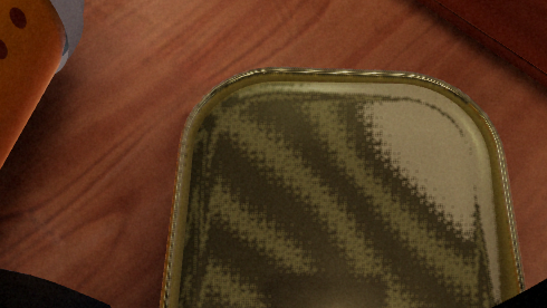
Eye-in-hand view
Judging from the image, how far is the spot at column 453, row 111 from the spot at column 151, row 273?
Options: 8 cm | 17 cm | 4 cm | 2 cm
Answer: 8 cm
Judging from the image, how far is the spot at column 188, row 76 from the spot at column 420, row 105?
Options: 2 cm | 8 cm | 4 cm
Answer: 8 cm
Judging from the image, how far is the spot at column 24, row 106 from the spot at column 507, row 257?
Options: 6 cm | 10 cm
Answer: 10 cm
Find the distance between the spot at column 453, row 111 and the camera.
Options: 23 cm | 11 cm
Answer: 11 cm
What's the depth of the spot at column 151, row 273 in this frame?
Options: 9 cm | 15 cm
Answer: 15 cm
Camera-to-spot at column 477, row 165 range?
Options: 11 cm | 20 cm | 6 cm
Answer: 11 cm
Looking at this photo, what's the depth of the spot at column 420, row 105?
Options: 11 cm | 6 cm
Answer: 11 cm
